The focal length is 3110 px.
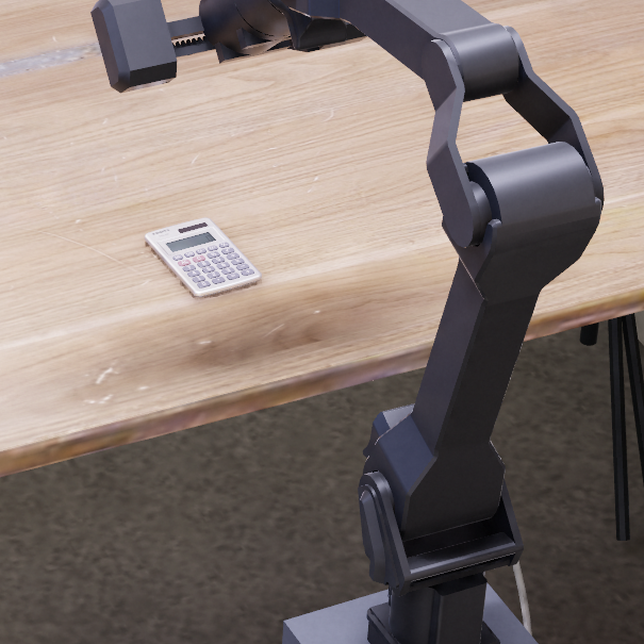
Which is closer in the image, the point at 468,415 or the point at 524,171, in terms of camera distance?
the point at 524,171

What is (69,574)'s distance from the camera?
3.362 metres

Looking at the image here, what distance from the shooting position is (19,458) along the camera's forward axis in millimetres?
2141

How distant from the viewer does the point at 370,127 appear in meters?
2.493

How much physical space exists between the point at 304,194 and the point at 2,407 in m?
0.356

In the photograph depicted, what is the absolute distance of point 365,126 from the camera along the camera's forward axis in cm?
249.4

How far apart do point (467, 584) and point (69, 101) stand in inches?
28.90

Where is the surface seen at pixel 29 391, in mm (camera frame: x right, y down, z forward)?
(-206, 49, 2185)

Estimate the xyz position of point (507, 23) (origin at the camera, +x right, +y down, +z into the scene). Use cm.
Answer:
(15.7, -25.3, 263.9)

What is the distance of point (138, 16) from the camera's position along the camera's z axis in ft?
6.578

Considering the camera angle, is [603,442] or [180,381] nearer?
[180,381]

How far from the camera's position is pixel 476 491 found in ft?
6.237

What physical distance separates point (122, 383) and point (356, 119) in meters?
0.403

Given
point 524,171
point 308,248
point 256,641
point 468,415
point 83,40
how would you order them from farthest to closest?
point 256,641
point 83,40
point 308,248
point 468,415
point 524,171

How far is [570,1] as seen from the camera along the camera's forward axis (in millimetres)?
2676

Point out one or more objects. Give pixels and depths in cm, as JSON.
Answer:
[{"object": "calculator", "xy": [200, 250], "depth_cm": 232.4}]

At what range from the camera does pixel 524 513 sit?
349.0 centimetres

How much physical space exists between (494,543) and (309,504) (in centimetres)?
157.1
